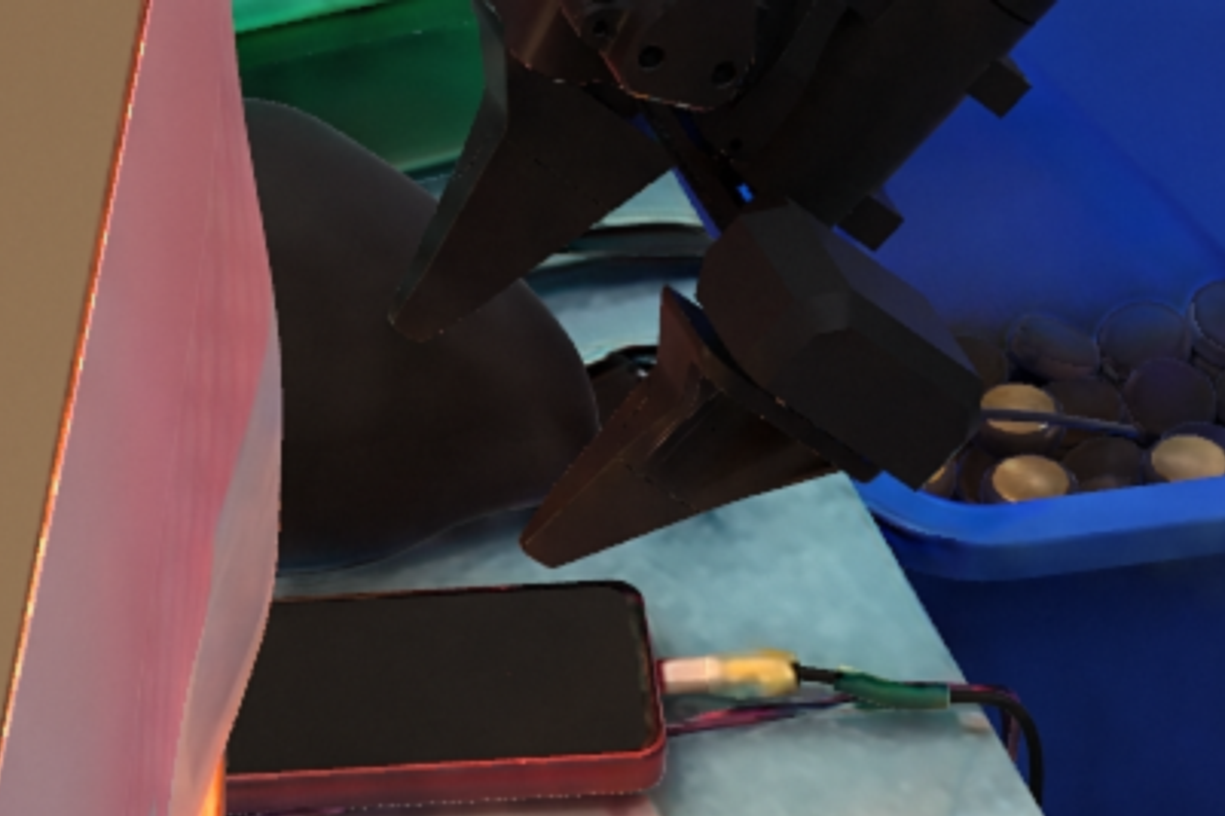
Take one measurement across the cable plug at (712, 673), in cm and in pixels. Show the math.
Actual size ~ 3.8 cm
Edge pixels: (656, 673), (800, 673)
Apparent size = 800 - 656 = 144 px
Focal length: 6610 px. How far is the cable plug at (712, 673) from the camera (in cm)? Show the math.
Distance from the camera = focal length * actual size / apparent size = 6610 * 3.8 / 144 = 174.4 cm
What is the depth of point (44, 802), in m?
1.163
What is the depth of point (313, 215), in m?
1.813
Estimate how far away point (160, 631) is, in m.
1.296
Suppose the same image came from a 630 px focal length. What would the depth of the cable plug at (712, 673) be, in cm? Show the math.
Distance from the camera = focal length * actual size / apparent size = 630 * 3.8 / 144 = 16.6 cm
